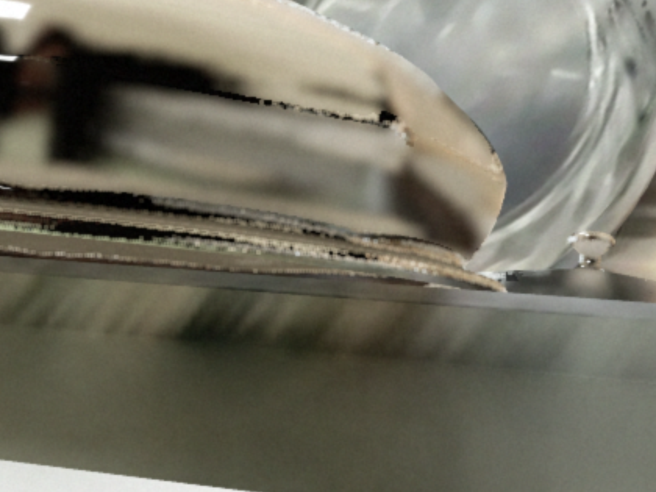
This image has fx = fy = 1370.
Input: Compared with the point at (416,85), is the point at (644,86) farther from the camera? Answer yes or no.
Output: Yes
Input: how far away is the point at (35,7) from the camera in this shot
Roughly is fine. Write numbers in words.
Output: Nineteen centimetres
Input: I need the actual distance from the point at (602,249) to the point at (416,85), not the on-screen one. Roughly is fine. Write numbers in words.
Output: Thirty centimetres
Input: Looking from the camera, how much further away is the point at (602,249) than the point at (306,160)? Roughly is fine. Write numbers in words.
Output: Thirty-two centimetres
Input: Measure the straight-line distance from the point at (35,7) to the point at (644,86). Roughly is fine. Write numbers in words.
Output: Fifty-two centimetres
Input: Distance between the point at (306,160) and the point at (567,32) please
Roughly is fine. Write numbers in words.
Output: Fifty-three centimetres
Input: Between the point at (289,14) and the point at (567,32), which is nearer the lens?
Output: The point at (289,14)
